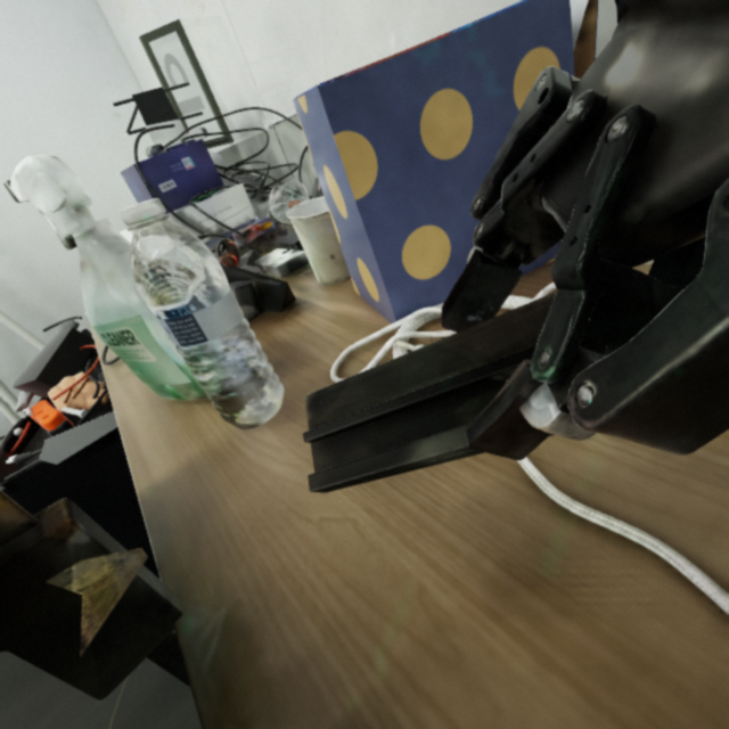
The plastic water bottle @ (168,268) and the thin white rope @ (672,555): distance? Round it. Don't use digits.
thirteen inches
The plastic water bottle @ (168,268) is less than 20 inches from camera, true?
yes
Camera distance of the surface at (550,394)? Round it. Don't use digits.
four inches
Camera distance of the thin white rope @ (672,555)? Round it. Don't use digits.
seven inches
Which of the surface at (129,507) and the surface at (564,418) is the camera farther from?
the surface at (129,507)
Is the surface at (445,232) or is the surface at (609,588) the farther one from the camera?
the surface at (445,232)
